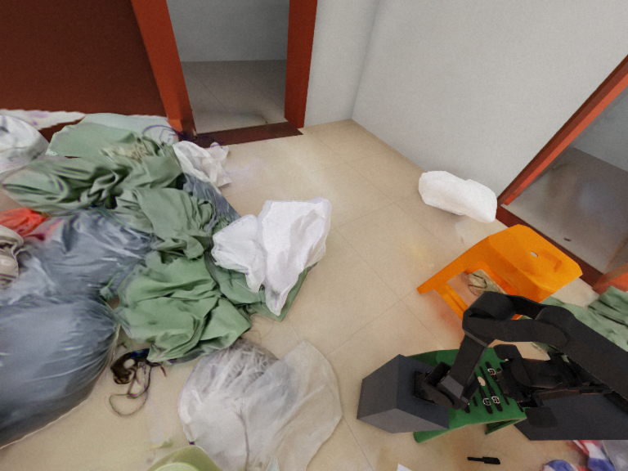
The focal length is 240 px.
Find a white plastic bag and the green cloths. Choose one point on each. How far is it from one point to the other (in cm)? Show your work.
White plastic bag: pixel (293, 231), depth ≈ 104.1 cm
Green cloths: pixel (185, 217), depth ≈ 119.8 cm
Gap in the image plane ≈ 56.1 cm
Depth gap = 119.8 - 104.1 = 15.7 cm
Straight-line distance = sqrt(gap in the image plane^2 + depth gap^2) = sqrt(56.1^2 + 15.7^2) = 58.3 cm
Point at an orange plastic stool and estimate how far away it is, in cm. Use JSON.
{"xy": [525, 272], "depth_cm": 89.2}
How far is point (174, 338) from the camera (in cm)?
88.2
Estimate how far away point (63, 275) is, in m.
0.990
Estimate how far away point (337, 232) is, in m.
1.546
